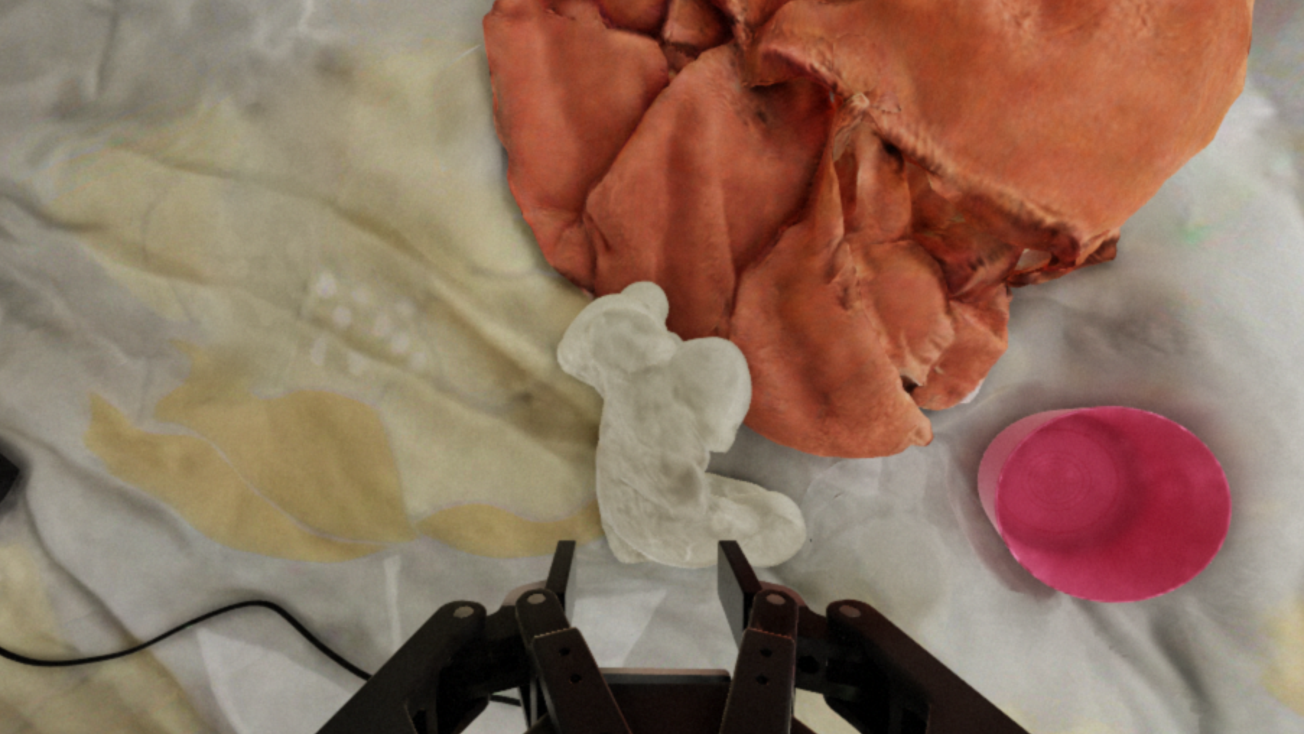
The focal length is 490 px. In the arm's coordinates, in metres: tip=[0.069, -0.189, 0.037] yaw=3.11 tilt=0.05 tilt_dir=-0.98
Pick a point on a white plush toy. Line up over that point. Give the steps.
White plush toy: at (680, 507)
Where the gripper would land: (642, 494)
Gap right in the image ≈ 0.020 m
Gap up in the image ≈ -0.003 m
Image right, in the arm's axes = (cos(yaw), sin(yaw)) = (cos(3.11), sin(3.11)) = (-1.000, 0.032)
Image up, in the arm's axes = (-sin(yaw), cos(yaw)) = (-0.032, -1.000)
Move = gap right * image right + gap up * image up = 0.020 * (-1.000, 0.032) + (-0.003) * (-0.032, -1.000) = (-0.020, 0.004) m
Goal = tip + move = (0.069, -0.189) + (-0.020, 0.004) = (0.049, -0.185) m
Distance to move = sqrt((-0.020)^2 + 0.004^2) = 0.02040 m
Lined up to begin with (within 0.02 m)? 0.02040 >= 0.02, so no
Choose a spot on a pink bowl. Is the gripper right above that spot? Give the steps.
Pink bowl: at (1069, 504)
Where the gripper would land: (642, 494)
Gap right in the image ≈ 0.294 m
Gap up in the image ≈ -0.028 m
Image right, in the arm's axes = (cos(yaw), sin(yaw)) = (cos(3.11), sin(3.11)) = (-1.000, 0.032)
Image up, in the arm's axes = (-sin(yaw), cos(yaw)) = (-0.032, -1.000)
Move = gap right * image right + gap up * image up = 0.294 * (-1.000, 0.032) + (-0.028) * (-0.032, -1.000) = (-0.293, 0.037) m
Goal = tip + move = (0.069, -0.189) + (-0.293, 0.037) = (-0.224, -0.152) m
Distance to move = sqrt((-0.293)^2 + 0.037^2) = 0.295 m
Lined up (within 0.02 m)? 0.295 >= 0.02, so no
